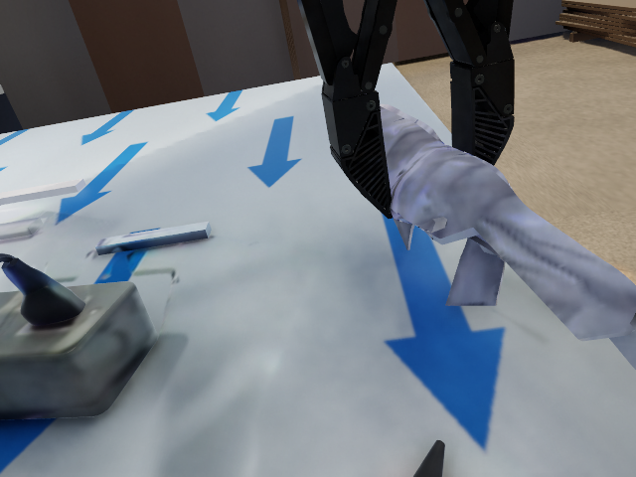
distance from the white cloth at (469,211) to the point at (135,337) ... 203 millimeters
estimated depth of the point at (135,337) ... 282 millimeters
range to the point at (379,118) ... 243 millimeters
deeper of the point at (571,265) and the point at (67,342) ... The point at (67,342)
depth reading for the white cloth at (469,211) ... 229 millimeters
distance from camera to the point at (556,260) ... 189 millimeters
